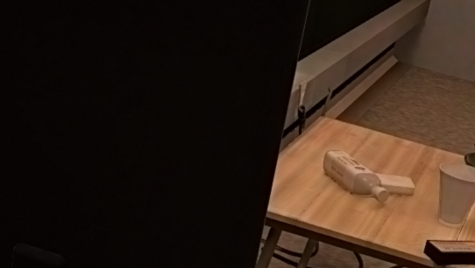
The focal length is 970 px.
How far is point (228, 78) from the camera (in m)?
0.901
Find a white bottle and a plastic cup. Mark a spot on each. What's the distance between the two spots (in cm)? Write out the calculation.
White bottle: at (347, 170), depth ≈ 214.7 cm
Plastic cup: at (452, 204), depth ≈ 205.6 cm
Gap in the image plane ≈ 23.4 cm
Depth gap = 214.7 - 205.6 = 9.1 cm
Distance = √(gap in the image plane² + depth gap²) = √(23.4² + 9.1²) = 25.1 cm
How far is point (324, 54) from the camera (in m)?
3.623
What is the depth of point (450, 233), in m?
2.055
